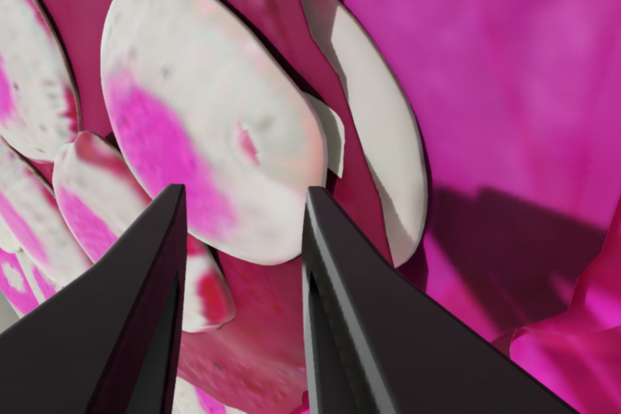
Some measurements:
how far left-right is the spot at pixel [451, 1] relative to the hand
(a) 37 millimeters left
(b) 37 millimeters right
b
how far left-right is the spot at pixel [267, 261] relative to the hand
3 millimeters right
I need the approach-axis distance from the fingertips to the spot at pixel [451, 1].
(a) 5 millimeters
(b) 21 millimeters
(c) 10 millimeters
b
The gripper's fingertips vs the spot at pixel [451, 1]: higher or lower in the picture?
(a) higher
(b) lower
b
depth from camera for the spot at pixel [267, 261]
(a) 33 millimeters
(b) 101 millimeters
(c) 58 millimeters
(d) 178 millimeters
d
